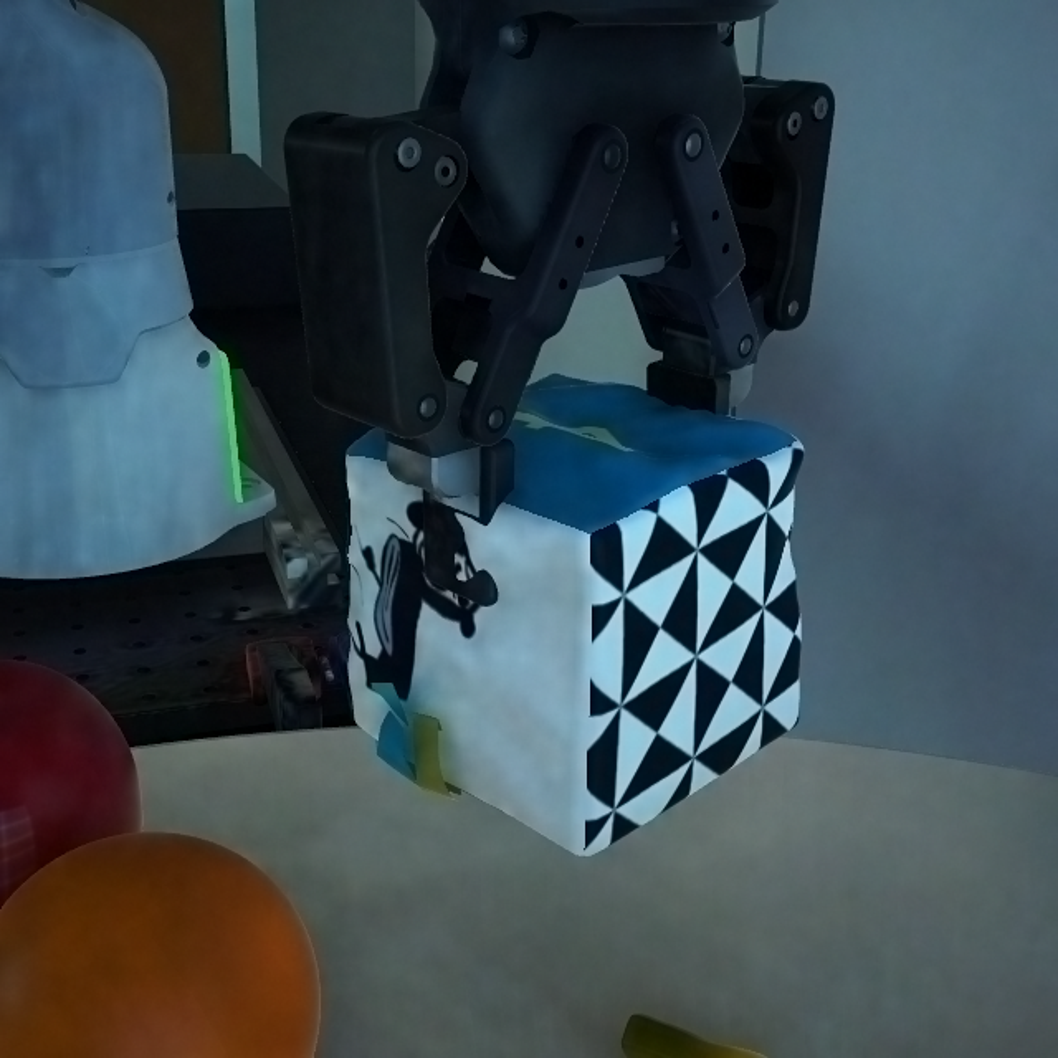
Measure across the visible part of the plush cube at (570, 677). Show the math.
Real span ≈ 11.6 cm
Edge pixels: (568, 849), (576, 378)
Span in the image = sqrt((576 - 568)^2 + (849 - 378)^2) = 471 px
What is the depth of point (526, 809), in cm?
32.1
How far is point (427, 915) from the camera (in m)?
0.38
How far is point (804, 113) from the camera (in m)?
0.33
